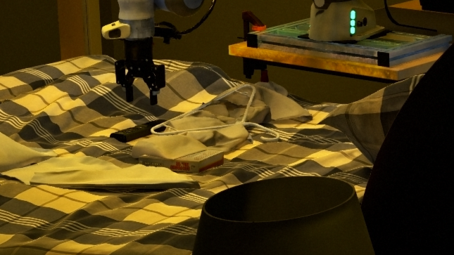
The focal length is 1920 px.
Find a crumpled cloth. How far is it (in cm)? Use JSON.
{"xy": [177, 146], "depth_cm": 455.9}
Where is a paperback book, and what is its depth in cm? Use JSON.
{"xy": [204, 159], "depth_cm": 446.1}
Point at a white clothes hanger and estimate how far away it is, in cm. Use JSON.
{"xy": [170, 133], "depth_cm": 464.3}
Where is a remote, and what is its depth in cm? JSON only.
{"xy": [135, 131], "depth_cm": 478.1}
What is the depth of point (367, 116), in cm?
417.9
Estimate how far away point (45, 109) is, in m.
4.916
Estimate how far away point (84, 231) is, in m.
3.925
